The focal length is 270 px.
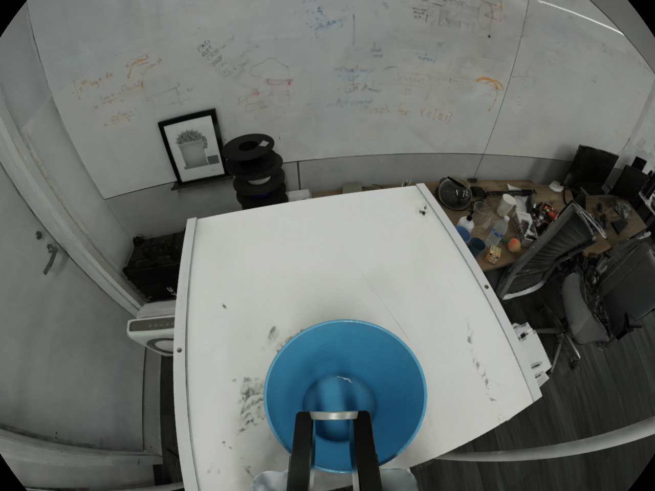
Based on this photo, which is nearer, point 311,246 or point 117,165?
point 311,246

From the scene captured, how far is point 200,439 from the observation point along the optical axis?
15.1 cm

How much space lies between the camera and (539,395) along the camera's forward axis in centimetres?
16.2

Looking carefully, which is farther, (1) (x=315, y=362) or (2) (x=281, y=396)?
(1) (x=315, y=362)

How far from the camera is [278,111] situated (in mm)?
998

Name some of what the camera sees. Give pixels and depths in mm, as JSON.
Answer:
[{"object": "grey office chair", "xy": [580, 313], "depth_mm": 1113}, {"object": "filament spool", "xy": [250, 149], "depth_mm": 964}]

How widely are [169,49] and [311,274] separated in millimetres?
1034

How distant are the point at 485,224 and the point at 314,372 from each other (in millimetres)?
1379

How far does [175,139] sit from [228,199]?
432mm

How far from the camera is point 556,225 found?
104.2 cm

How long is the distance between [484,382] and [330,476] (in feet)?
0.475

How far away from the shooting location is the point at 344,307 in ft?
0.755

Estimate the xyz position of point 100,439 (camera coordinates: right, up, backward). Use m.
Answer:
(-1.138, -0.971, -0.733)

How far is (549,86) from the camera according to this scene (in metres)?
0.973

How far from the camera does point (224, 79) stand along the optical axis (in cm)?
83.9

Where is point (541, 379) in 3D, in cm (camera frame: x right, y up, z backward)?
(92.5, -57.8, -79.0)

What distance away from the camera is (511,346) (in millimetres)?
197

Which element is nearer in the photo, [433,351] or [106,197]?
[433,351]
